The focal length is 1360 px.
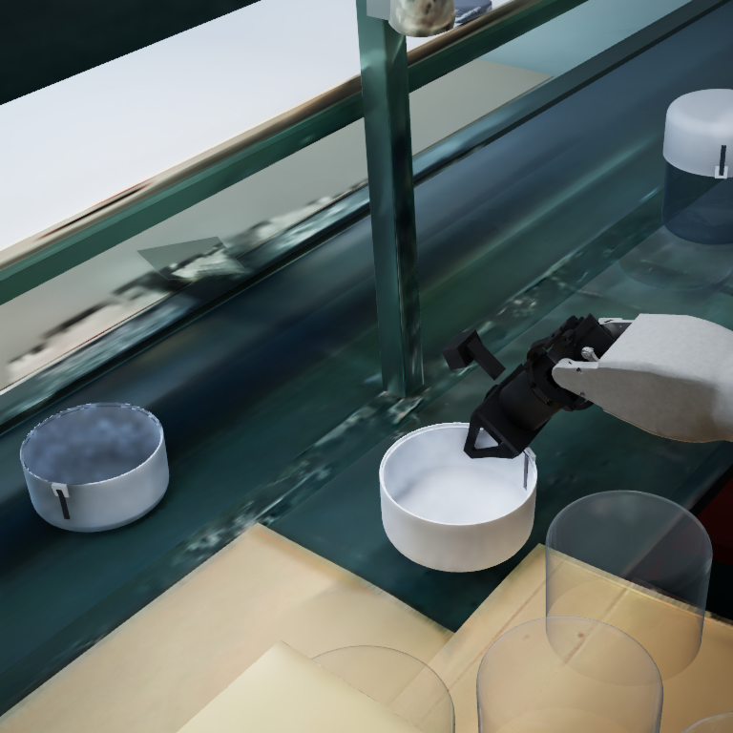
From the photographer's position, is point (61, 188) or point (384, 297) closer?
point (61, 188)

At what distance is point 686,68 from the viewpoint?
2777 mm

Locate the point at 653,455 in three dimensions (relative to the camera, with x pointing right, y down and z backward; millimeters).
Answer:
(353, 110, -1674)

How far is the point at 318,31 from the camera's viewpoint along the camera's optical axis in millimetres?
1757

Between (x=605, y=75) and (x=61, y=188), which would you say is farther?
(x=605, y=75)

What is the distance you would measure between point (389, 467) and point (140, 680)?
35.4 cm

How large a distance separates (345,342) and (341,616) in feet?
1.891

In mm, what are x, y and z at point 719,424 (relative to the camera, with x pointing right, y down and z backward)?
(331, 54, -1278)

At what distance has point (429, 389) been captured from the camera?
182.0 centimetres

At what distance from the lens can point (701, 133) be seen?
6.613 feet

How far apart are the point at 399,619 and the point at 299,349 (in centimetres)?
58.6

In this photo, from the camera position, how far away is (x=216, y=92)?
1.596 metres

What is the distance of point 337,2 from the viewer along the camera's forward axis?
1857 millimetres

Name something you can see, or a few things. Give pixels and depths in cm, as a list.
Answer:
- green pole (396, 315): 174.3 cm
- white bowl (452, 512): 153.3 cm

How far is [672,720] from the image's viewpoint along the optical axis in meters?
1.295

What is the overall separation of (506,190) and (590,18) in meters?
0.905

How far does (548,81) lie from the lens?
2.748 metres

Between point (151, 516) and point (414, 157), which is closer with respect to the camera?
point (151, 516)
